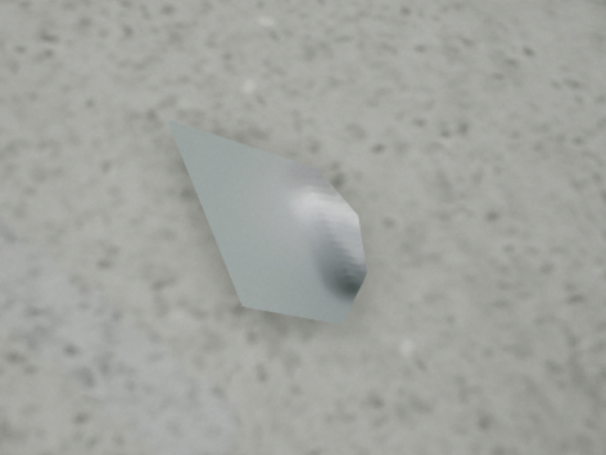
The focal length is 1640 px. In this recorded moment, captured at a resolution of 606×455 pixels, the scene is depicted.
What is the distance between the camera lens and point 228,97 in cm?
36.3

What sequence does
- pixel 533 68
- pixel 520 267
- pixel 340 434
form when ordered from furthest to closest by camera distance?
pixel 533 68
pixel 520 267
pixel 340 434

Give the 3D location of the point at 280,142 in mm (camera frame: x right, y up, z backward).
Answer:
(-5, 19, -357)

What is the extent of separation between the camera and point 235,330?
32.9 cm

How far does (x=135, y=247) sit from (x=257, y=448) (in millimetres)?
52

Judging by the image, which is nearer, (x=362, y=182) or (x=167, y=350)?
(x=167, y=350)

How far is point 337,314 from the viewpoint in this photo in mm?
328

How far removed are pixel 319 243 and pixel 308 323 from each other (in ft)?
0.058

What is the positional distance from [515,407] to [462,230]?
43 millimetres

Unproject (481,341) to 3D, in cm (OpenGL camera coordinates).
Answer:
(3.6, -2.3, -33.2)

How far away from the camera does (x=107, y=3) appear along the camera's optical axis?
37.6cm

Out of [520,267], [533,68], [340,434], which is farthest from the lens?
[533,68]

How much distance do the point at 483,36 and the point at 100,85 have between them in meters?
0.089

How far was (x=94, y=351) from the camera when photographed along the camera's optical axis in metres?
0.323

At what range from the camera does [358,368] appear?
0.326m

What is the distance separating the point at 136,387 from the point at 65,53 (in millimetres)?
87

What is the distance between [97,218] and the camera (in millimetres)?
342

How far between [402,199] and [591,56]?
0.063m

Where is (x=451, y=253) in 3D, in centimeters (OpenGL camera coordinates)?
(3.1, -0.5, -34.4)

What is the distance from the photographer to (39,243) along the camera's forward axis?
0.337 m

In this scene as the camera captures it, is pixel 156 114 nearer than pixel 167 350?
No

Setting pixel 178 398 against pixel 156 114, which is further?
pixel 156 114

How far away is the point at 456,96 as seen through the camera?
1.210 feet
